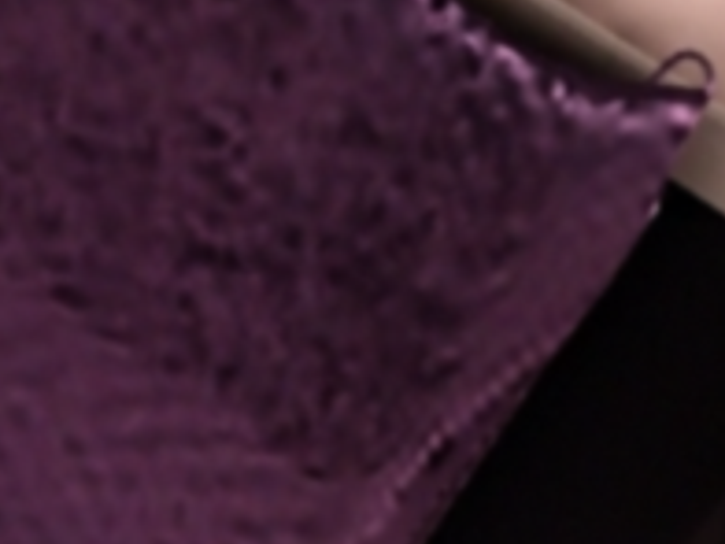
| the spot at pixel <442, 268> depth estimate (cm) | 16.9 |
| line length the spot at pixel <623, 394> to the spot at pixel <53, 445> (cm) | 5.5 |
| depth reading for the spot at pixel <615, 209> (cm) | 16.8 |
